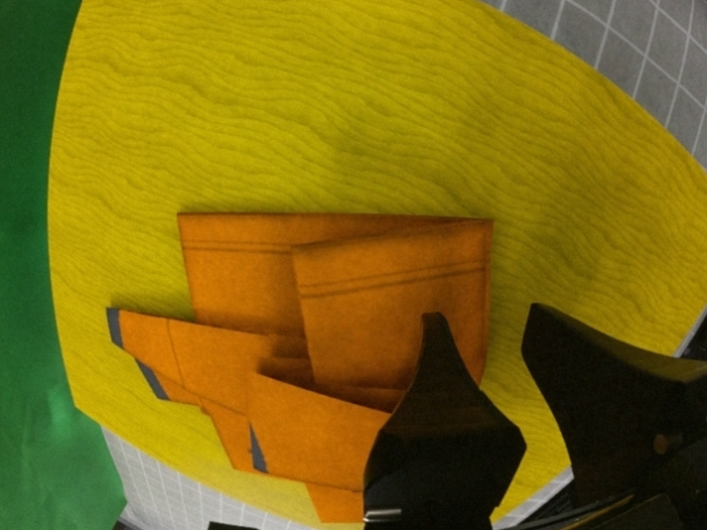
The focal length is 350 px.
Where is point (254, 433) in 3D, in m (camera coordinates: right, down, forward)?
(-0.047, 0.080, 0.147)

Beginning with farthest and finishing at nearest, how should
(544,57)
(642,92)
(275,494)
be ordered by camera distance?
(275,494), (642,92), (544,57)

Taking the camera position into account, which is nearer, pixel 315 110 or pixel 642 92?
pixel 315 110

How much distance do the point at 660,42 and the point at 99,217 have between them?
414mm

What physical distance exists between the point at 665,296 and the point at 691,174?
0.234ft

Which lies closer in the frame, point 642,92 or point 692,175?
point 692,175

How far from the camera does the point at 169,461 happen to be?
10.54 inches

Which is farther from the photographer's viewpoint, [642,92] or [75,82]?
[642,92]

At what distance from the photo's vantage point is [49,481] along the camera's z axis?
0.999ft

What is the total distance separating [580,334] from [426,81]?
0.363 feet

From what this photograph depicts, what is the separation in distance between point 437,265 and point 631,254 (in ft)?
0.36

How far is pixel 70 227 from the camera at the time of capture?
7.12 inches

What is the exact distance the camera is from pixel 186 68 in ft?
0.45

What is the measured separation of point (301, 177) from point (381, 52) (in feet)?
0.21

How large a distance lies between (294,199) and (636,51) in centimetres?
26.5

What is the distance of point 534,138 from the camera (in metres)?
0.13

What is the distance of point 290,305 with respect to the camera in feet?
0.56

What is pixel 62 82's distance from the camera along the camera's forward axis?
143 mm

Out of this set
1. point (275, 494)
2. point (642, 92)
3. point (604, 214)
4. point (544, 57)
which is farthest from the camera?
point (275, 494)

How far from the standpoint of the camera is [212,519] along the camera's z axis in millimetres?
487

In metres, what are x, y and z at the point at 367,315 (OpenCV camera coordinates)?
(0.006, 0.020, 0.136)

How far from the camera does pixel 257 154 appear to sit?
0.15m

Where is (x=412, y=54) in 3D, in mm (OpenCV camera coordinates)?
(24, -87, 124)
